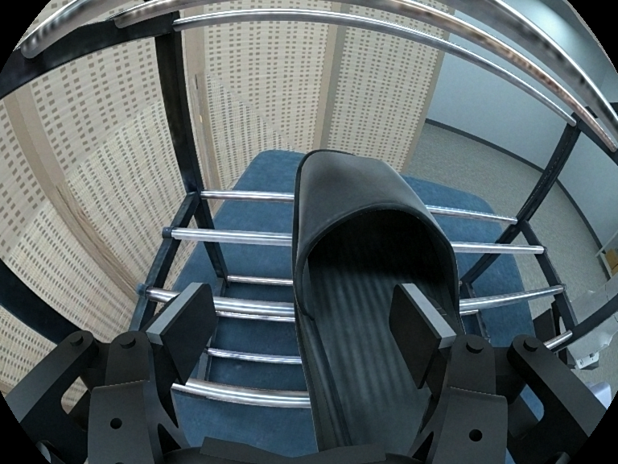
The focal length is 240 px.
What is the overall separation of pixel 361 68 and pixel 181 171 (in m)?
0.898

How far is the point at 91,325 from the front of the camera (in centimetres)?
47.0

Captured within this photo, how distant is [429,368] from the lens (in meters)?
0.056

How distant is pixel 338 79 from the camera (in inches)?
32.41

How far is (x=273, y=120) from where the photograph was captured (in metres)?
0.861

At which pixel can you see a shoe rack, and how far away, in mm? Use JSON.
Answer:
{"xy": [162, 22], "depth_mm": 92}

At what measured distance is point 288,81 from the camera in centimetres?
76.5

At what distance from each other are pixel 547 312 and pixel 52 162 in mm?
1185

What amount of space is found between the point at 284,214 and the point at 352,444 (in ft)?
1.383

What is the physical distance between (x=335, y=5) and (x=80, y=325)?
4.358 ft

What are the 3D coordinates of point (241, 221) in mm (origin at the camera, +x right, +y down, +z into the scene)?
(-132, -21, 451)

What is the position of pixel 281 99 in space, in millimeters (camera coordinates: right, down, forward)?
(-105, -501, 808)

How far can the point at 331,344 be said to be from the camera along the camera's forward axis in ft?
0.374

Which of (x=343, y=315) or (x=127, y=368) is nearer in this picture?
(x=127, y=368)

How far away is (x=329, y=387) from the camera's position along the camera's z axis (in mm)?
88

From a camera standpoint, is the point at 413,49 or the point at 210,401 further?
the point at 413,49

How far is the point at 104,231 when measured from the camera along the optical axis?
48.9 cm
